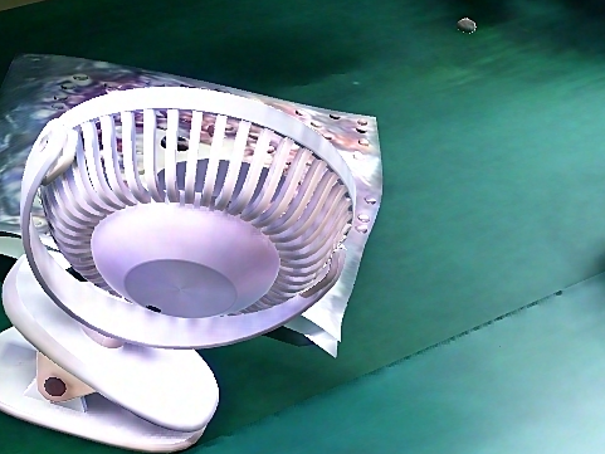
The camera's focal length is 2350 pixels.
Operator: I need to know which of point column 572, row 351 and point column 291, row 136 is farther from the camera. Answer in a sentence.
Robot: Between point column 291, row 136 and point column 572, row 351, the one that lies farther from the camera is point column 572, row 351.
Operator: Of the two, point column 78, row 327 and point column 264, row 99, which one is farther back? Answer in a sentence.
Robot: Between point column 78, row 327 and point column 264, row 99, the one lying at greater depth is point column 264, row 99.
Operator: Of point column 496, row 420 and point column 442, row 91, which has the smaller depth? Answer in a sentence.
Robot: In the depth comparison of point column 496, row 420 and point column 442, row 91, the closer one is point column 496, row 420.
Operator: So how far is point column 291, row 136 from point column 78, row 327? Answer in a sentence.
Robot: The actual distance between point column 291, row 136 and point column 78, row 327 is close to 154 millimeters.
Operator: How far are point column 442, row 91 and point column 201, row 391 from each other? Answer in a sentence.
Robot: As the crow flies, point column 442, row 91 to point column 201, row 391 is 407 millimeters.
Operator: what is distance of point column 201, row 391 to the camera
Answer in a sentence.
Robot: Point column 201, row 391 has a depth from the camera of 1132 millimeters.
